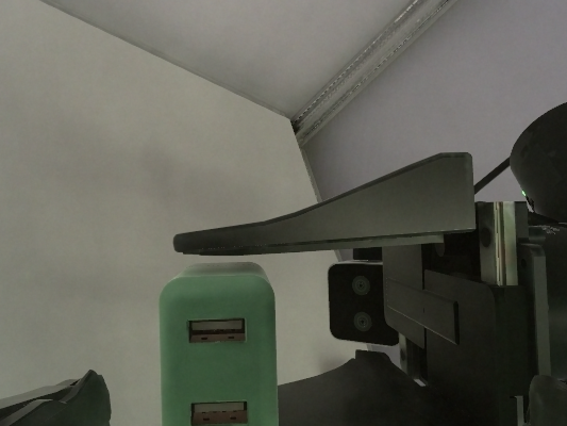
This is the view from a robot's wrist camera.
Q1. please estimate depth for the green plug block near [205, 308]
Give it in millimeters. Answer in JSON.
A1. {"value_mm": 108}

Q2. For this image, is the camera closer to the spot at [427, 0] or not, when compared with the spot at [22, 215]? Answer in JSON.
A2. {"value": false}

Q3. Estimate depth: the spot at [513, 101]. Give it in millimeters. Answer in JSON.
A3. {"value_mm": 530}

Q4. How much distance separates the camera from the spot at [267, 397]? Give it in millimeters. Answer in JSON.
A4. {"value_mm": 109}

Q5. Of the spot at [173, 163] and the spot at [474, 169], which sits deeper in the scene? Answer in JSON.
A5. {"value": "spot at [474, 169]"}

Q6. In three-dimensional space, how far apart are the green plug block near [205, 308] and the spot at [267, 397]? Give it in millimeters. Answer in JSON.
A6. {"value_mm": 24}

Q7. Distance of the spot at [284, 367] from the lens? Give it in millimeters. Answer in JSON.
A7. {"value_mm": 411}

